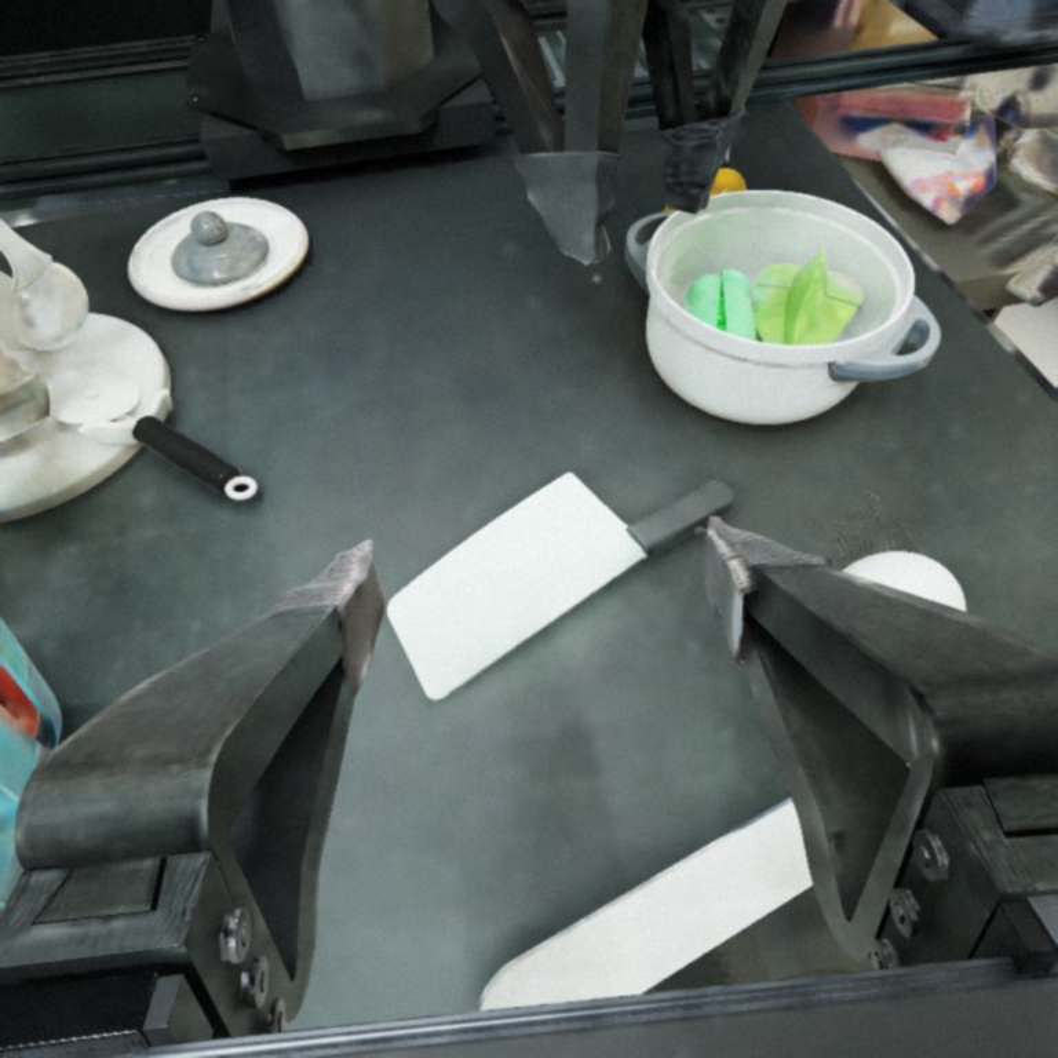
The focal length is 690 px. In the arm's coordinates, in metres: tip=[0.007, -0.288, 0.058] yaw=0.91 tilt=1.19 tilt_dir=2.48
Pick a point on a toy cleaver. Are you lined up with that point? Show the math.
Toy cleaver: at (558, 526)
Going straight down, the gripper lands at: (543, 731)
Offset right in the image: about 0.013 m
Offset up in the image: about 0.082 m
Image right, in the arm's axes = (cos(yaw), sin(yaw)) = (cos(0.91), sin(0.91)) = (0.614, 0.790)
Image up, in the arm's axes = (-sin(yaw), cos(yaw)) = (-0.790, 0.614)
Move = offset right * image right + offset up * image up = 0.013 * (0.614, 0.790) + 0.082 * (-0.790, 0.614) = (-0.057, 0.061) m
Target = tip + move = (0.007, -0.288) + (-0.057, 0.061) = (-0.050, -0.227) m
Distance to move = sqrt((-0.057)^2 + 0.061^2) = 0.083 m
Lined up (within 0.02 m)? 0.083 >= 0.02, so no
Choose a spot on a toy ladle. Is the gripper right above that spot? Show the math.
Toy ladle: at (36, 321)
Going straight down, the gripper lands at: (543, 731)
Offset right in the image: about -0.210 m
Offset up in the image: about 0.182 m
Image right, in the arm's axes = (cos(yaw), sin(yaw)) = (cos(0.91), sin(0.91)) = (0.614, 0.790)
Image up, in the arm's axes = (-sin(yaw), cos(yaw)) = (-0.790, 0.614)
Move = offset right * image right + offset up * image up = -0.210 * (0.614, 0.790) + 0.182 * (-0.790, 0.614) = (-0.273, -0.054) m
Target = tip + move = (0.007, -0.288) + (-0.273, -0.054) = (-0.266, -0.342) m
Distance to move = sqrt((-0.273)^2 + (-0.054)^2) = 0.278 m
Lined up (within 0.02 m)? 0.278 >= 0.02, so no
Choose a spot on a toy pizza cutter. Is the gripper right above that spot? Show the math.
Toy pizza cutter: at (120, 396)
Going straight down, the gripper lands at: (543, 731)
Offset right in the image: about -0.192 m
Offset up in the image: about 0.175 m
Image right, in the arm's axes = (cos(yaw), sin(yaw)) = (cos(0.91), sin(0.91)) = (0.614, 0.790)
Image up, in the arm's axes = (-sin(yaw), cos(yaw)) = (-0.790, 0.614)
Move = offset right * image right + offset up * image up = -0.192 * (0.614, 0.790) + 0.175 * (-0.790, 0.614) = (-0.256, -0.044) m
Target = tip + move = (0.007, -0.288) + (-0.256, -0.044) = (-0.249, -0.332) m
Distance to move = sqrt((-0.256)^2 + (-0.044)^2) = 0.260 m
Lined up (within 0.02 m)? 0.260 >= 0.02, so no
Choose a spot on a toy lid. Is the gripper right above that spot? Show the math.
Toy lid: at (219, 244)
Going straight down, the gripper lands at: (543, 731)
Offset right in the image: about -0.164 m
Offset up in the image: about 0.293 m
Image right, in the arm's axes = (cos(yaw), sin(yaw)) = (cos(0.91), sin(0.91)) = (0.614, 0.790)
Image up, in the arm's axes = (-sin(yaw), cos(yaw)) = (-0.790, 0.614)
Move = offset right * image right + offset up * image up = -0.164 * (0.614, 0.790) + 0.293 * (-0.790, 0.614) = (-0.332, 0.050) m
Target = tip + move = (0.007, -0.288) + (-0.332, 0.050) = (-0.325, -0.238) m
Distance to move = sqrt((-0.332)^2 + 0.050^2) = 0.336 m
Lined up (within 0.02 m)? 0.336 >= 0.02, so no
